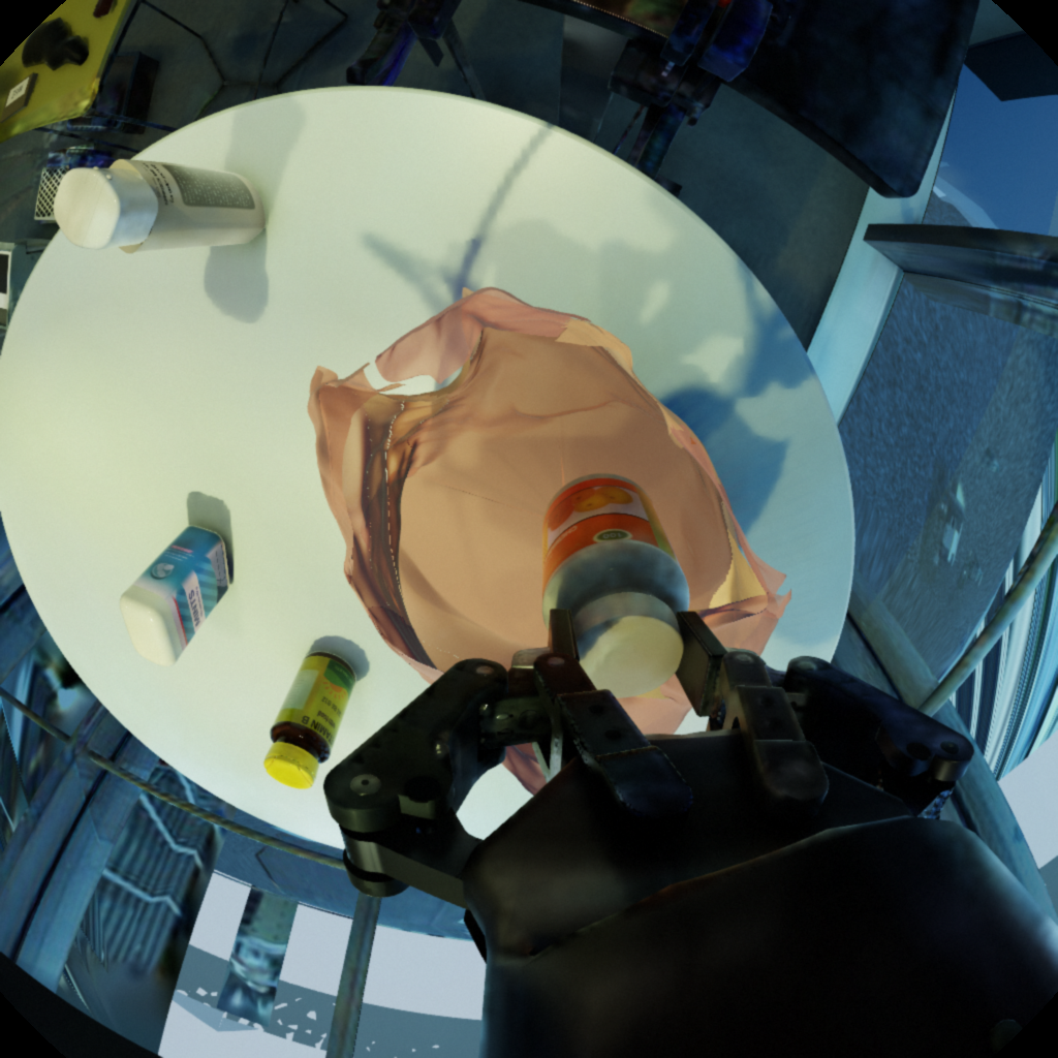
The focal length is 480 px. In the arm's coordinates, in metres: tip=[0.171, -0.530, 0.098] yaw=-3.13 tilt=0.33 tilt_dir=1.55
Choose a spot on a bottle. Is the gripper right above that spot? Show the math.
Bottle: pixel (327, 681)
Going straight down, the gripper lands at: (608, 565)
Error right in the image ≈ -0.188 m
Error up in the image ≈ -0.163 m
Image right, in the arm's axes = (cos(yaw), sin(yaw)) = (cos(-3.13), sin(-3.13)) = (-1.000, -0.012)
Image up, in the arm's axes = (-sin(yaw), cos(yaw)) = (0.012, -1.000)
Move = error right · image right + error up · image up = -0.188 · (-1.000, -0.012) + (-0.163) · (0.012, -1.000) = (0.186, 0.165) m
New position = tip + move = (0.171, -0.530) + (0.186, 0.165) = (0.357, -0.365) m
Length of the move = √(0.186² + 0.165²) = 0.249 m
Lined up (within 0.02 m)? 0.249 ≥ 0.02, so no
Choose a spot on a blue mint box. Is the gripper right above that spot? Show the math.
Blue mint box: pixel (177, 611)
Going straight down, the gripper lands at: (608, 565)
Error right in the image ≈ -0.260 m
Error up in the image ≈ -0.063 m
Image right, in the arm's axes = (cos(yaw), sin(yaw)) = (cos(-3.13), sin(-3.13)) = (-1.000, -0.012)
Image up, in the arm's axes = (-sin(yaw), cos(yaw)) = (0.012, -1.000)
Move = error right · image right + error up · image up = -0.260 · (-1.000, -0.012) + (-0.063) · (0.012, -1.000) = (0.259, 0.066) m
New position = tip + move = (0.171, -0.530) + (0.259, 0.066) = (0.430, -0.464) m
Length of the move = √(0.259² + 0.066²) = 0.267 m
Lined up (within 0.02 m)? 0.267 ≥ 0.02, so no
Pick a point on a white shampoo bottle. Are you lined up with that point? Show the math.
White shampoo bottle: pixel (231, 205)
Going straight down, the gripper lands at: (608, 565)
Error right in the image ≈ -0.184 m
Error up in the image ≈ 0.163 m
Image right, in the arm's axes = (cos(yaw), sin(yaw)) = (cos(-3.13), sin(-3.13)) = (-1.000, -0.012)
Image up, in the arm's axes = (-sin(yaw), cos(yaw)) = (0.012, -1.000)
Move = error right · image right + error up · image up = -0.184 · (-1.000, -0.012) + 0.163 · (0.012, -1.000) = (0.186, -0.161) m
New position = tip + move = (0.171, -0.530) + (0.186, -0.161) = (0.357, -0.691) m
Length of the move = √(0.186² + (-0.161)²) = 0.246 m
Lined up (within 0.02 m)? 0.246 ≥ 0.02, so no
